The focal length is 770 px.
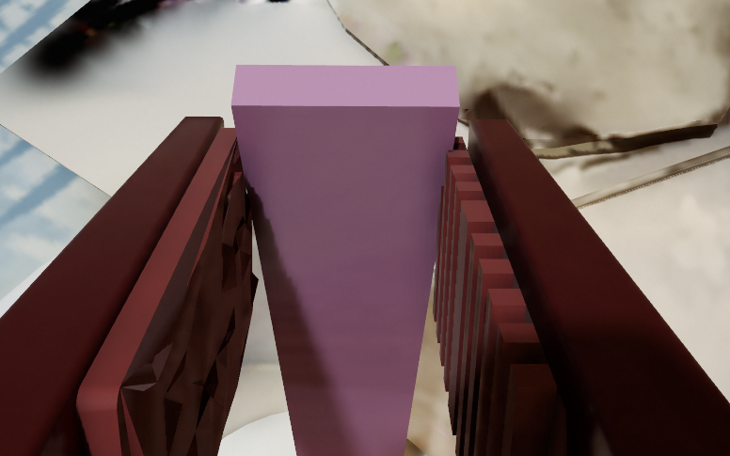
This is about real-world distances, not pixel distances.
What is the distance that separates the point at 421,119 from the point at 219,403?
29mm

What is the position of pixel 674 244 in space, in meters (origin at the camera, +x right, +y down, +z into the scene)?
(0.101, 0.006, 0.249)

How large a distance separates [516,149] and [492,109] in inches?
7.82

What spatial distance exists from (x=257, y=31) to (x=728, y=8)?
173 millimetres

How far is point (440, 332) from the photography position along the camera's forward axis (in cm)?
7.7

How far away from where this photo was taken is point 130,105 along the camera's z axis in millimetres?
272

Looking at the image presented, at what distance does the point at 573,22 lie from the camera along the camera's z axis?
10.62 inches

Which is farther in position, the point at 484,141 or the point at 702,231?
the point at 702,231

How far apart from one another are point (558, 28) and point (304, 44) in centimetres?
9.2

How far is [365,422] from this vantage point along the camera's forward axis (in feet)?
0.416

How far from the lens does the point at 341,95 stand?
0.066 m

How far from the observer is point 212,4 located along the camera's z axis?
0.293 metres

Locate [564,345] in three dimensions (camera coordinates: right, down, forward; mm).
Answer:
(11, 6, 41)

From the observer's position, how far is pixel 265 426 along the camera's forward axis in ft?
0.679

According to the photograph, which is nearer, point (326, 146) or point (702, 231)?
point (326, 146)

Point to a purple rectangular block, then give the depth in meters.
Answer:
[367, 204], 0.077 meters

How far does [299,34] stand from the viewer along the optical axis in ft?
0.941

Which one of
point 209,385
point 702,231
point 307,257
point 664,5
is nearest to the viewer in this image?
point 209,385
